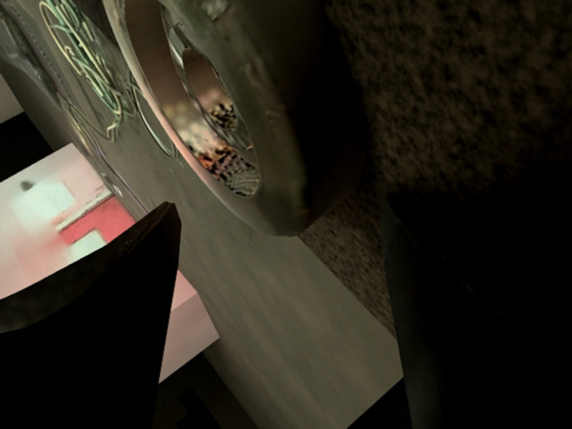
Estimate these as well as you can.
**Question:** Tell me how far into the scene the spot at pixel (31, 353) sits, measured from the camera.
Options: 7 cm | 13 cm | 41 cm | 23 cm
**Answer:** 7 cm

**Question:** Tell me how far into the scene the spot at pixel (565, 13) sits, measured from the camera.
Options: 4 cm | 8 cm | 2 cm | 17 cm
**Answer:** 8 cm

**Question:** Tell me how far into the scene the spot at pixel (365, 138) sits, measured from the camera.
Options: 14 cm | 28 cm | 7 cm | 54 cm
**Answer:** 14 cm

